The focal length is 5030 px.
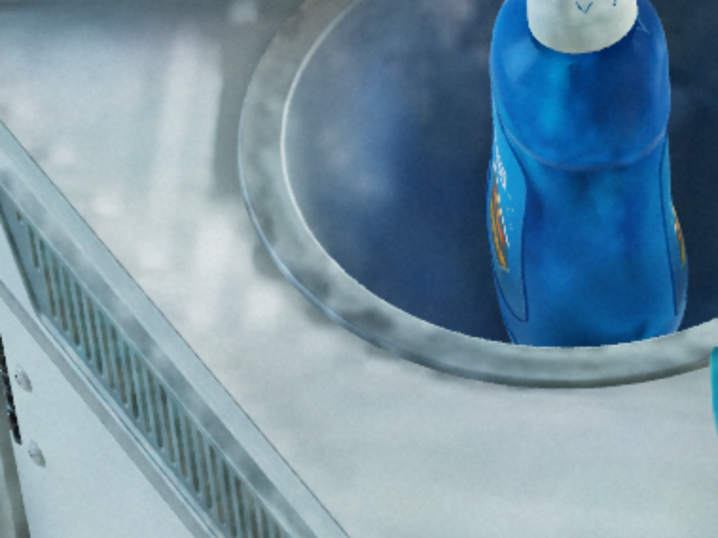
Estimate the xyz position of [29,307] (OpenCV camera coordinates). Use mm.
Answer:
(-86, 10, 1316)

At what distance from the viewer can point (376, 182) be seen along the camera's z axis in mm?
1277

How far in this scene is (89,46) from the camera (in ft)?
4.133

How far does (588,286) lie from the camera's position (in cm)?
122.0

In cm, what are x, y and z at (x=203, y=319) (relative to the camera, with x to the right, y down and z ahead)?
(-3.7, 1.2, 119.5)

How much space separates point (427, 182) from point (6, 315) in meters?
0.125

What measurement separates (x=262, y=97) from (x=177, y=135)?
0.076 ft

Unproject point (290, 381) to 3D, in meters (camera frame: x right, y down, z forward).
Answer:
(-0.016, 0.026, 1.180)

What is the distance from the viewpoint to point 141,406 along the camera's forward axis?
4.109 ft

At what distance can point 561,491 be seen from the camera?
1.152 meters

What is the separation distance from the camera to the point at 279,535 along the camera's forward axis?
1201 millimetres

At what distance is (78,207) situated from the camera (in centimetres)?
122.3

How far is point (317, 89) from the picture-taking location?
1.258 metres

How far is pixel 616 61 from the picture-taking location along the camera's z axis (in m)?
1.191
